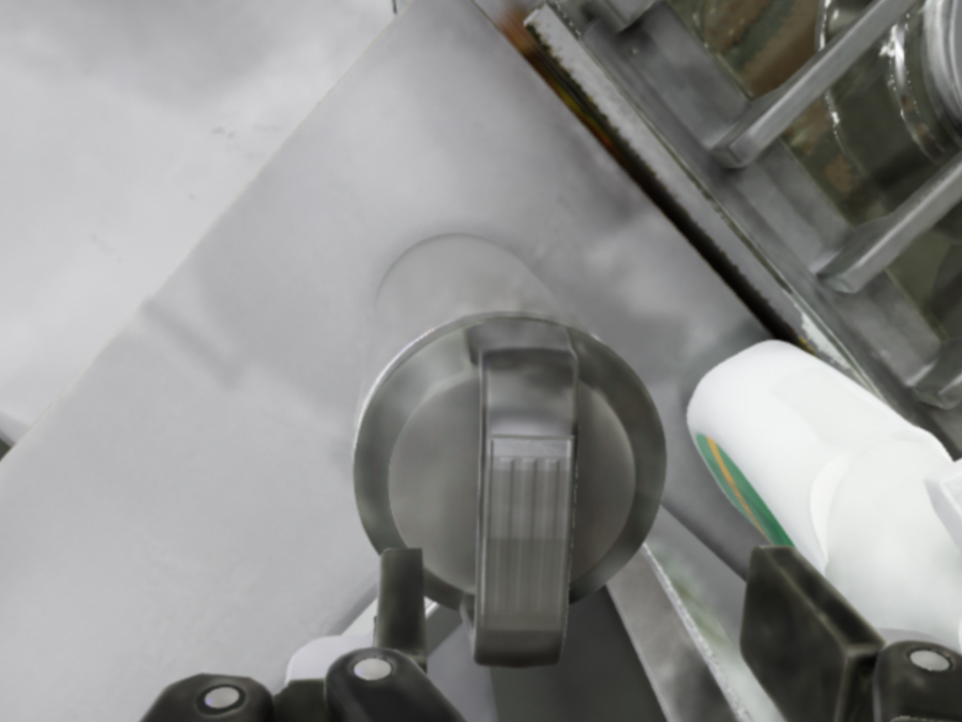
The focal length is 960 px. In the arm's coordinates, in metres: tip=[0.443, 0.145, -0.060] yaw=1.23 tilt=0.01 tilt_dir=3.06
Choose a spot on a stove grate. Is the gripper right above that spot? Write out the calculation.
Stove grate: at (744, 158)
Spot straight below the gripper: (564, 542)
Gap right in the image ≈ 0.079 m
Gap up in the image ≈ 0.070 m
Image right, in the arm's axes = (cos(yaw), sin(yaw)) = (cos(1.23), sin(1.23)) = (0.334, 0.942)
Image up, in the arm's axes = (-sin(yaw), cos(yaw)) = (-0.942, 0.334)
Move = gap right × image right + gap up × image up = 0.079 × (0.334, 0.942) + 0.070 × (-0.942, 0.334) = (-0.040, 0.098) m
New position = tip + move = (0.443, 0.145) + (-0.040, 0.098) = (0.403, 0.243) m
Length of the move = √((-0.040)² + 0.098²) = 0.106 m
Lined up (within 0.02 m)? 0.106 ≥ 0.02, so no
